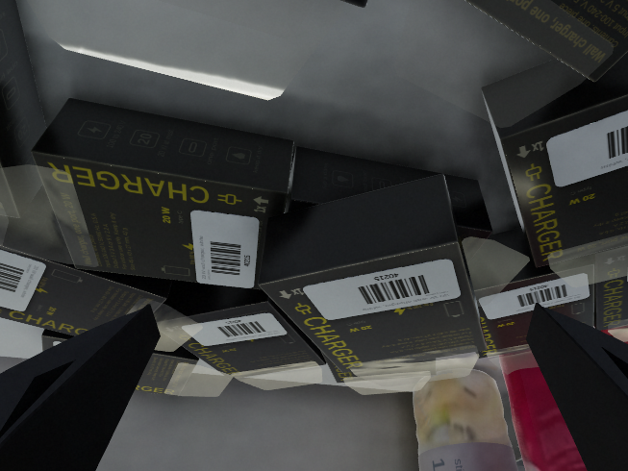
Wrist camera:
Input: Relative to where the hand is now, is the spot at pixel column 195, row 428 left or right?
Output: left
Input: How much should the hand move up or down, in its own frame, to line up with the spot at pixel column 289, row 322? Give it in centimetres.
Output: 11.4 down
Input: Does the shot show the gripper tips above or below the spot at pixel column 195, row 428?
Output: above
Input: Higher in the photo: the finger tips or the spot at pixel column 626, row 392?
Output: the finger tips
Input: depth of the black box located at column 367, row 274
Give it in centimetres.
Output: 15.5
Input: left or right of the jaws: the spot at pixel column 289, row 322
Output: left
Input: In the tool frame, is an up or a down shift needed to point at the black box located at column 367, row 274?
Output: down
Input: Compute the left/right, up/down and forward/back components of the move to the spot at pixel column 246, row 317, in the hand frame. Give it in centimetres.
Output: 6.1 left, 10.5 down, 10.7 forward
